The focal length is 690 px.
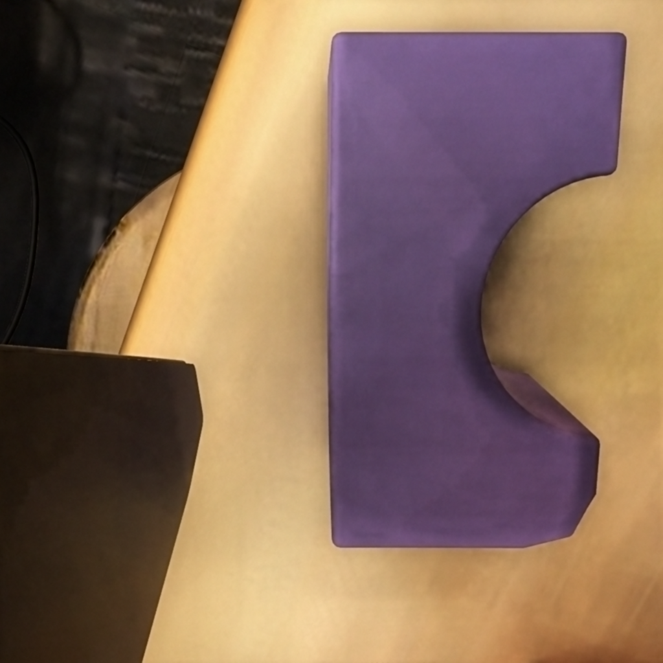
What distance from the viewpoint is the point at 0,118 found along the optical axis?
322mm

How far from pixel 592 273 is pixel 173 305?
8.3cm

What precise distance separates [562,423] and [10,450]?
3.35 inches

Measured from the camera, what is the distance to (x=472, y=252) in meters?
0.097

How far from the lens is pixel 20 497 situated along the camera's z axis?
0.047 meters

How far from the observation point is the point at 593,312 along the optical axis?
0.449ft

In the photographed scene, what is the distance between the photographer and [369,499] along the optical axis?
4.16 inches

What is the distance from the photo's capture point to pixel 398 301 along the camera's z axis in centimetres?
9.9

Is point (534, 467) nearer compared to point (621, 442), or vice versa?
point (534, 467)

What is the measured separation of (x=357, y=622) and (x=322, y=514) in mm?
27

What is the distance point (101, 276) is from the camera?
1.488ft

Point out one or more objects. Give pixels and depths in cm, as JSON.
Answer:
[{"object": "purple block", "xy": [425, 219], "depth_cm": 9.6}]

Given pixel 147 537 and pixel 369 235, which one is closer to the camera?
pixel 147 537

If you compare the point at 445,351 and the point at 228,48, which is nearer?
the point at 445,351

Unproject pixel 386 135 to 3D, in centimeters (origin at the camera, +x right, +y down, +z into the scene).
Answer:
(0.8, -2.7, 9.4)

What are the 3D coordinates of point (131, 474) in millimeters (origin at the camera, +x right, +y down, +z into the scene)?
(-20, 15, 70)

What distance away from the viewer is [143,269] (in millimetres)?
453

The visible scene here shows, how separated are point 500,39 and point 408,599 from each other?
114 millimetres
